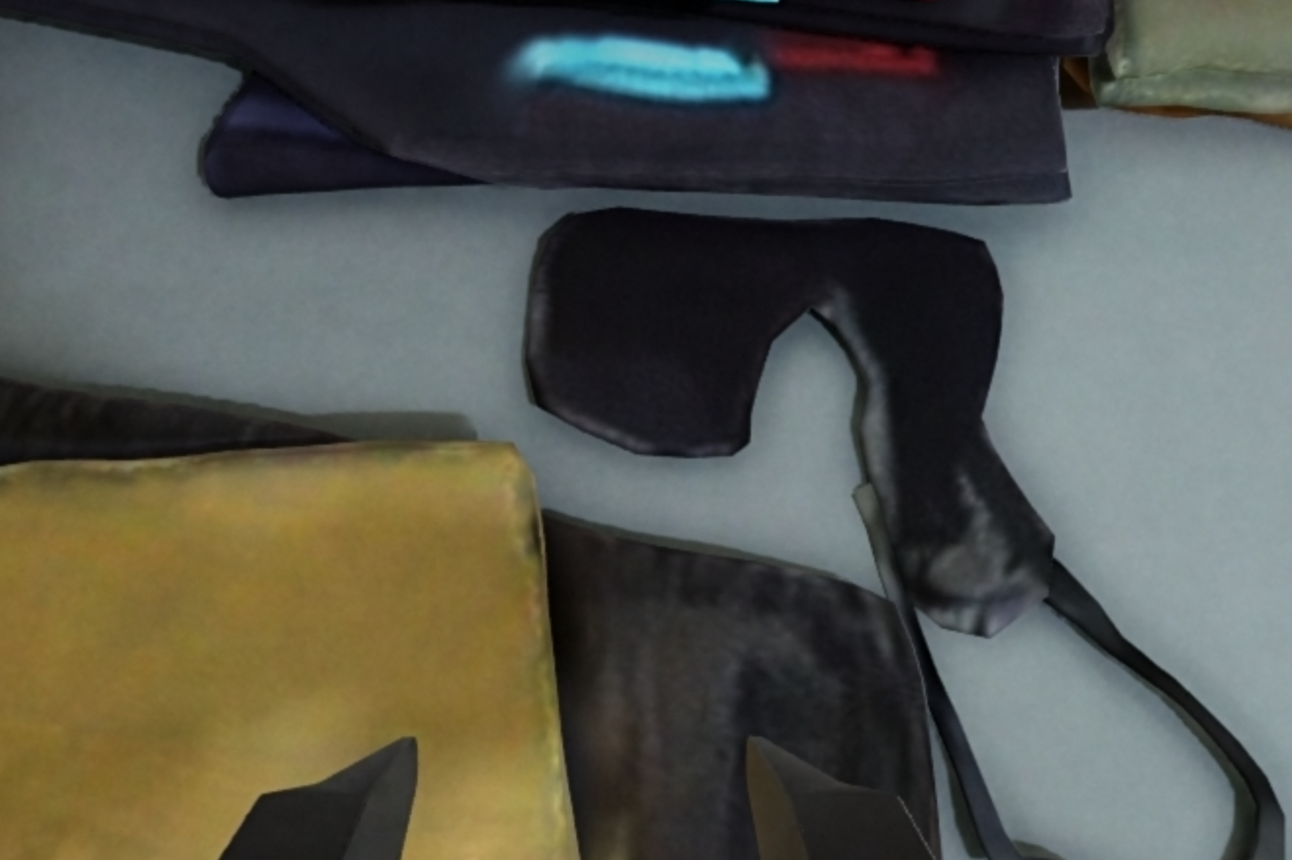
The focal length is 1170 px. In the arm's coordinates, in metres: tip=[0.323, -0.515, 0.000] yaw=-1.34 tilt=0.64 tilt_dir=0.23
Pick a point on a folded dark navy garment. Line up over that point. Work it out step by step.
Folded dark navy garment: pixel (689, 91)
Spot straight below the gripper: (583, 804)
Error right in the picture ≈ 0.022 m
Error up in the picture ≈ 0.152 m
Picture right, in the arm's axes = (cos(yaw), sin(yaw)) = (cos(-1.34), sin(-1.34)) = (0.229, -0.973)
Picture up, in the arm's axes = (-sin(yaw), cos(yaw)) = (0.973, 0.229)
Move = error right × picture right + error up × picture up = 0.022 × (0.229, -0.973) + 0.152 × (0.973, 0.229) = (0.153, 0.013) m
New position = tip + move = (0.323, -0.515) + (0.153, 0.013) = (0.476, -0.502) m
Distance to move = √(0.153² + 0.013²) = 0.154 m
Lined up before moving (within 0.02 m)? 0.154 ≥ 0.02, so no
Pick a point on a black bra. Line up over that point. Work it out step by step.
Black bra: pixel (689, 310)
Spot straight below the gripper: (583, 804)
Error right in the picture ≈ 0.023 m
Error up in the picture ≈ 0.111 m
Picture right, in the arm's axes = (cos(yaw), sin(yaw)) = (cos(-1.34), sin(-1.34)) = (0.229, -0.973)
Picture up, in the arm's axes = (-sin(yaw), cos(yaw)) = (0.973, 0.229)
Move = error right × picture right + error up × picture up = 0.023 × (0.229, -0.973) + 0.111 × (0.973, 0.229) = (0.113, 0.003) m
New position = tip + move = (0.323, -0.515) + (0.113, 0.003) = (0.436, -0.512) m
Distance to move = √(0.113² + 0.003²) = 0.113 m
Lined up before moving (within 0.02 m)? 0.113 ≥ 0.02, so no
